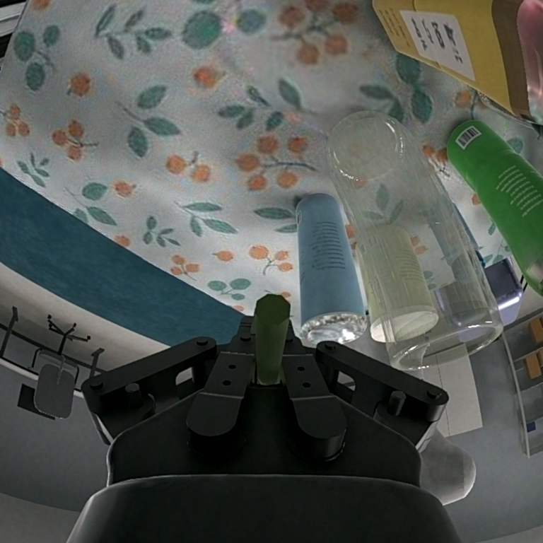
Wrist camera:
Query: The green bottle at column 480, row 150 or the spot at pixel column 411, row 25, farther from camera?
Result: The green bottle at column 480, row 150
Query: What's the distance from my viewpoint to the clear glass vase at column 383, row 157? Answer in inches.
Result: 6.0 in
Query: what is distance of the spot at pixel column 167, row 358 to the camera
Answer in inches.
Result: 3.6 in
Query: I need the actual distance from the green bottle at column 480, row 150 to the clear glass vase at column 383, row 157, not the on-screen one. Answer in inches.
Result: 4.4 in
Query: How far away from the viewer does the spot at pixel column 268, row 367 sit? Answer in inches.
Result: 3.1 in
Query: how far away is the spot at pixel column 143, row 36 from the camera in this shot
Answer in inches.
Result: 5.4 in
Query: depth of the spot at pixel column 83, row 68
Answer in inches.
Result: 5.8 in
